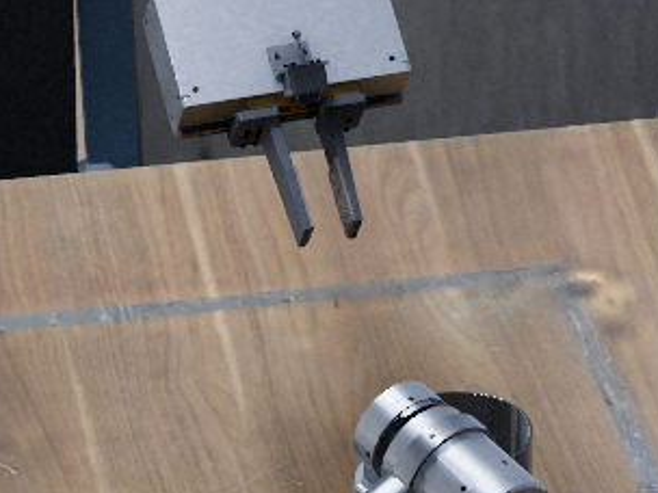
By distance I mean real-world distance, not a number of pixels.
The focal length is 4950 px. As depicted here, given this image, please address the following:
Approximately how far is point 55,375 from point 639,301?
411 millimetres

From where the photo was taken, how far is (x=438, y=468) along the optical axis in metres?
2.486

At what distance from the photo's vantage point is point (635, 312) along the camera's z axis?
343.0cm

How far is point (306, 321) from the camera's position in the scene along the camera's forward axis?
135.14 inches

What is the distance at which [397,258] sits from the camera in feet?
11.508

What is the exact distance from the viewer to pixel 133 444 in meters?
3.294

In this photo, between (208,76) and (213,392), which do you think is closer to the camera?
(208,76)

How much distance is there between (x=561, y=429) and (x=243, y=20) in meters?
0.393

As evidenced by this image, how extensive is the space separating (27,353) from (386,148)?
38.3cm

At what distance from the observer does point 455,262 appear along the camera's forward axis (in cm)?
350.0

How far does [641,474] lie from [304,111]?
0.354m

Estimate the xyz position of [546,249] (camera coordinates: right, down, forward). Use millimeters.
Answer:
(154, 2, 3513)

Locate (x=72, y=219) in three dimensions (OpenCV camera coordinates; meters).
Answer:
(-0.185, -0.020, 3.572)

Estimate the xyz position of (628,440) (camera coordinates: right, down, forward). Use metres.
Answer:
(0.199, 0.129, 3.281)

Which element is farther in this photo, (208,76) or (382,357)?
(382,357)

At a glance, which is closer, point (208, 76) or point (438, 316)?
point (208, 76)

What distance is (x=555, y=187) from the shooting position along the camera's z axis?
359.5cm

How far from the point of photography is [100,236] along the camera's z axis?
3.548 metres

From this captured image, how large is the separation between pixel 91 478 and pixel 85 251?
310mm

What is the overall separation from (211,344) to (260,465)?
0.543 feet

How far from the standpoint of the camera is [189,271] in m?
3.499
